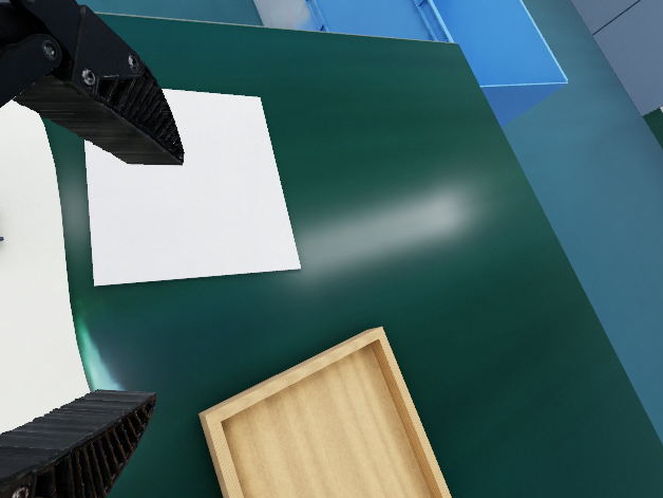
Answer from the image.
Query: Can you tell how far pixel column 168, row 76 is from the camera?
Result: about 37 cm
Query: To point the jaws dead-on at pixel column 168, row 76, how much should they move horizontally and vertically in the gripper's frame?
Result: left 9 cm; up 19 cm
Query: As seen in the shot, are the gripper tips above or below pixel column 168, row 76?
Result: below
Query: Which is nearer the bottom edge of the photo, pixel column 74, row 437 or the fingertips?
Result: pixel column 74, row 437
